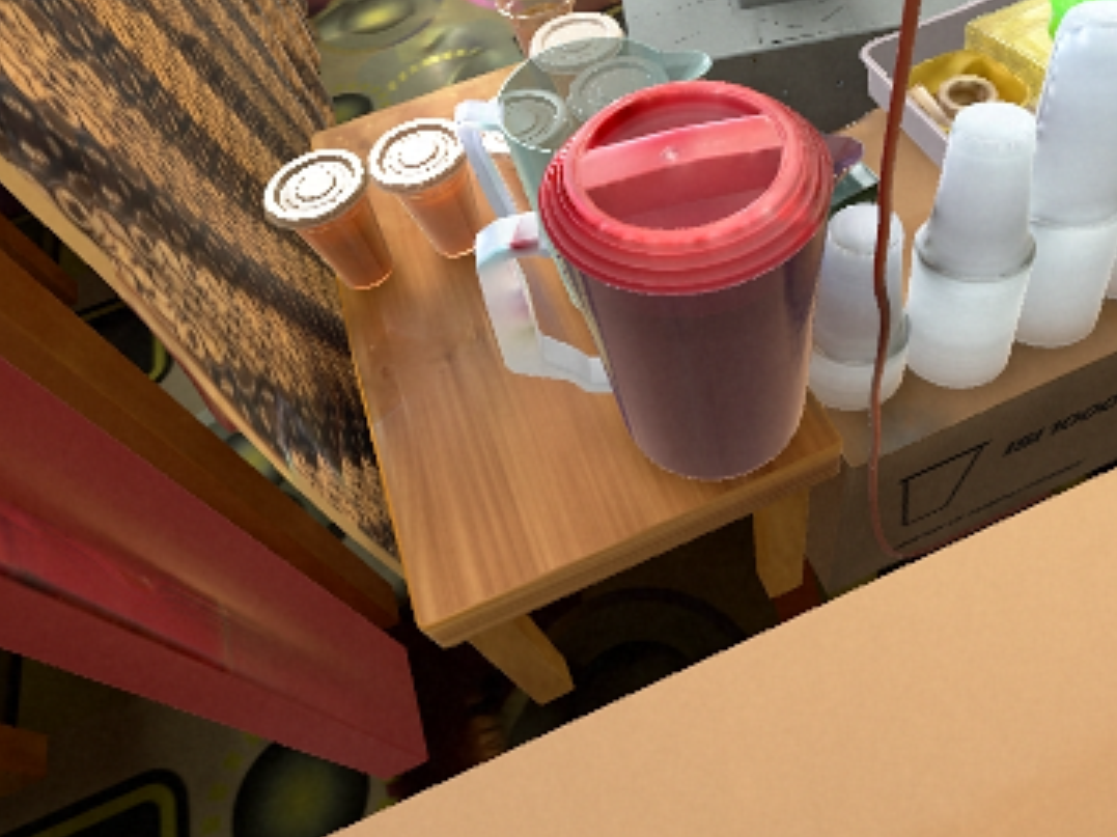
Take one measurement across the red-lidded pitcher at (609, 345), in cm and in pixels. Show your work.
Actual span ~ 20.8 cm
Opposite edges: (498, 344), (811, 347)
Span in the image = sqrt((811 - 498)**2 + (347 - 344)**2) = 313 px
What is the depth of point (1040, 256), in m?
0.639
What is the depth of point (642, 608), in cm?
91.0
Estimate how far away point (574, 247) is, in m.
0.426
